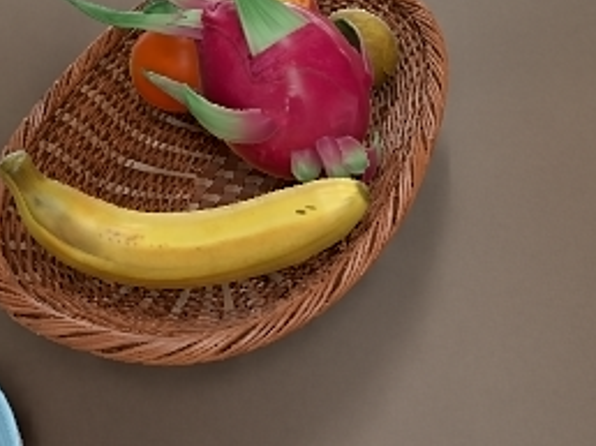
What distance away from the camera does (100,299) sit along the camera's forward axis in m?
0.434

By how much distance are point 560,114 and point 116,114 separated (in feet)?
1.025

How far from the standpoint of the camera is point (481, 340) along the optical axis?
1.367 ft

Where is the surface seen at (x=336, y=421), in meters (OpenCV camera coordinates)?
(0.020, 0.097, 0.397)

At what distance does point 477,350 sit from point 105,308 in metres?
0.203

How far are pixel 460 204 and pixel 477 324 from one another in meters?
0.086

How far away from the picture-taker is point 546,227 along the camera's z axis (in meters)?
0.459

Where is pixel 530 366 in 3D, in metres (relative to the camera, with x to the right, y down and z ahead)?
(0.122, 0.073, 0.405)

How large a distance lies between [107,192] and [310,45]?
17.2cm

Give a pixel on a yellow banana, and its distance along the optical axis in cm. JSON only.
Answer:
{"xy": [109, 239], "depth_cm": 41.4}

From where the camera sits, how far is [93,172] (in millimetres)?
491

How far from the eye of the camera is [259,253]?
0.407 m

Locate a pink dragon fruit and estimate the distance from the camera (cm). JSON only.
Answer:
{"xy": [310, 79], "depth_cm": 41.2}

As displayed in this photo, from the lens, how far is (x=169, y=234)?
1.359 ft

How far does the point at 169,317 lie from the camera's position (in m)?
0.426

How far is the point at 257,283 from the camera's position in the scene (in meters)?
0.443
